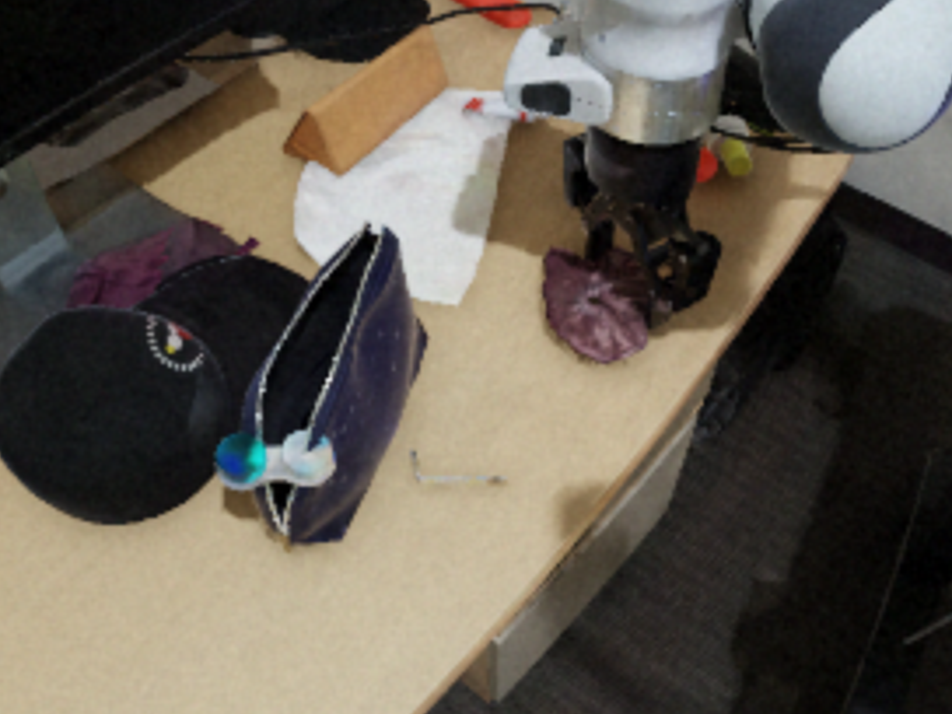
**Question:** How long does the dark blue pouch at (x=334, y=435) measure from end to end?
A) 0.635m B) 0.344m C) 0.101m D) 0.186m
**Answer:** D)

